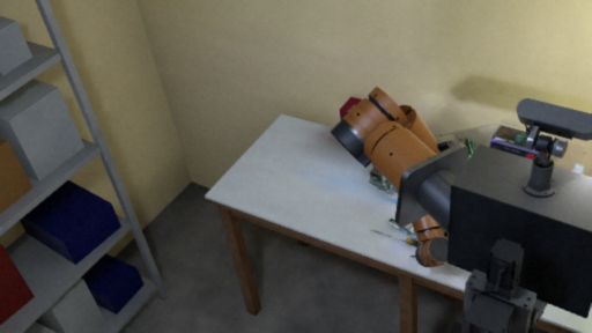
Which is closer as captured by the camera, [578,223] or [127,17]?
[578,223]

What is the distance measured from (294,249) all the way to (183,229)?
0.628m

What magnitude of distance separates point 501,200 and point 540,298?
0.285 meters

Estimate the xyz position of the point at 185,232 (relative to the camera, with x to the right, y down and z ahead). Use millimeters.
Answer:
(-582, 351, 3414)

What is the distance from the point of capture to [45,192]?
231.6cm

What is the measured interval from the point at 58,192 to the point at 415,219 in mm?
1704

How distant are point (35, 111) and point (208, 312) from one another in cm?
125.4

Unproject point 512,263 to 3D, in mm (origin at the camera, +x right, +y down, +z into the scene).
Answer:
(435, 194, 1298)

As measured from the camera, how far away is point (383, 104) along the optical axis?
171.1 cm

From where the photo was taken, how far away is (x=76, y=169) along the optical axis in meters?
2.409

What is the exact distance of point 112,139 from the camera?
3.102m

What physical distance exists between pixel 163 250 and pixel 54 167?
1058 mm

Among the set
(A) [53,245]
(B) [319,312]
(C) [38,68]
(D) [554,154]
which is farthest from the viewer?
(B) [319,312]

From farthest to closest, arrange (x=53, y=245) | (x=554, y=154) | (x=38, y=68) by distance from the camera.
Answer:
(x=53, y=245) > (x=38, y=68) > (x=554, y=154)

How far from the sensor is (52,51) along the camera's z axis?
7.260 ft

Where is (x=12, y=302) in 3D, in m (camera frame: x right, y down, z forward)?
(-1.062, 0.508, 2.423)

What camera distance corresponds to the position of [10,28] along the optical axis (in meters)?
2.095

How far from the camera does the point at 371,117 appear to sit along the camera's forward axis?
1.713 metres

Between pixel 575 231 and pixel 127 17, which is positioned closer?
pixel 575 231

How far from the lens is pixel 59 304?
262.1 cm

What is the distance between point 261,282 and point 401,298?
99.9cm

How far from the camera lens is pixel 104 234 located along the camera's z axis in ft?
8.768

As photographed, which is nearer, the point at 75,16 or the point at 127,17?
the point at 75,16
